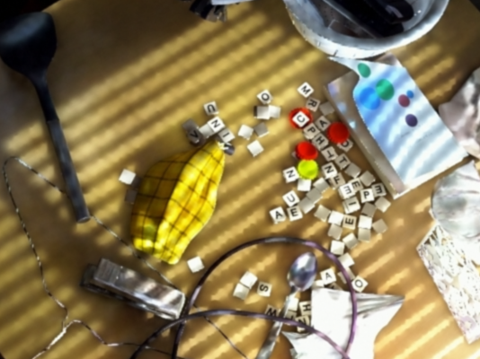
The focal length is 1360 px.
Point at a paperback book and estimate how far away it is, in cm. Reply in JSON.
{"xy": [400, 154], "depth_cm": 198.7}
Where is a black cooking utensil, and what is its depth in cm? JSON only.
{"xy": [18, 49], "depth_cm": 194.7}
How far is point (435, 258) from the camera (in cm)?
196.5
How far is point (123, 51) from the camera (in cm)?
200.7
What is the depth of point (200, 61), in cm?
202.6
